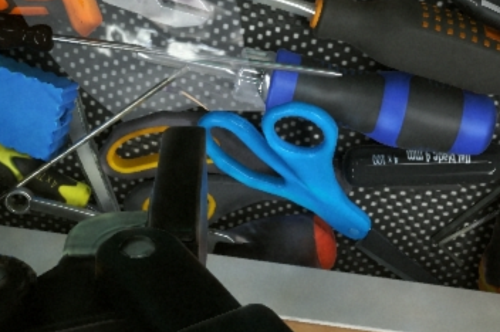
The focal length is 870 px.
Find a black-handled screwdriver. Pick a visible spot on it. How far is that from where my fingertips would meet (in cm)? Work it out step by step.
Where the fingertips would meet: pixel (373, 163), depth ≈ 16.4 cm
Black-handled screwdriver: pixel (14, 29), depth ≈ 42.4 cm
Ahead = object depth − fingertip depth = 42.4 − 16.4 = 26.0 cm
Right of the fingertips ≈ -13.7 cm
Down from the fingertips ≈ -6.4 cm
Distance = √(ahead² + right² + down²) = √(26.0² + (-13.7)² + (-6.4)²) = 30.1 cm
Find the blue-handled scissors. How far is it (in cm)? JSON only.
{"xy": [304, 170], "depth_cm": 45.0}
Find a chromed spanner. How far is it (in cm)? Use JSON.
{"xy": [63, 212], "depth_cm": 46.8}
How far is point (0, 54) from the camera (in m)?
0.454
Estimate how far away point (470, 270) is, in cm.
51.4
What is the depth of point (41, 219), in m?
0.511
